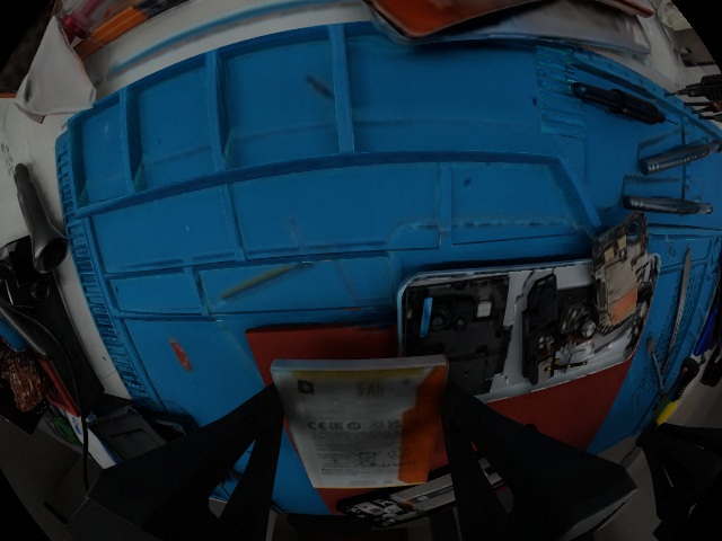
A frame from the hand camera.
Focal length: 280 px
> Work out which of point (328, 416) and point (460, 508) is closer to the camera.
Point (460, 508)
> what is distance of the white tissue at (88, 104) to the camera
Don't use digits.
Seventy-four millimetres
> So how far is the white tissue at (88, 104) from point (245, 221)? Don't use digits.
One hundred ten millimetres
